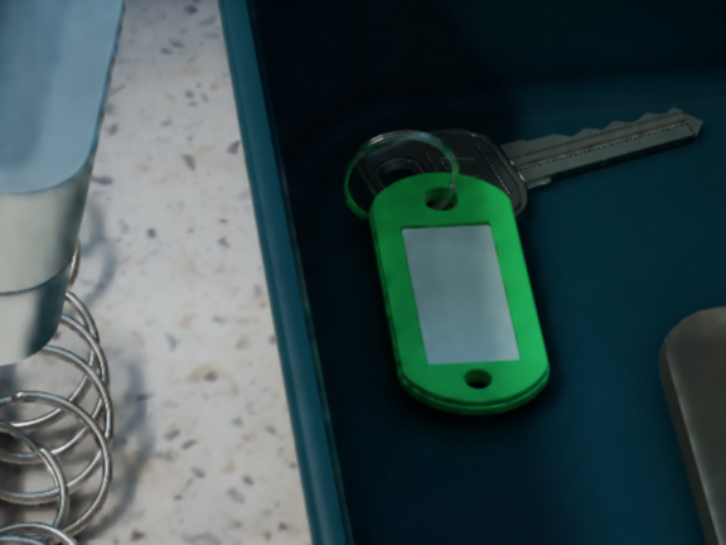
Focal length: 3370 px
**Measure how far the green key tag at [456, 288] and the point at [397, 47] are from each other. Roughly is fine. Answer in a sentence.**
It's about 0.05 metres.

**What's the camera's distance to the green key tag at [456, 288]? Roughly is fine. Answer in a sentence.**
Its depth is about 0.49 metres.

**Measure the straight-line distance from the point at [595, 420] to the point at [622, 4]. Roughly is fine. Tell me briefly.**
Just about 0.08 metres.

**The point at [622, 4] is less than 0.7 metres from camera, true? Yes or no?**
yes

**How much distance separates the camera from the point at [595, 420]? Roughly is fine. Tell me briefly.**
0.48 metres from the camera.

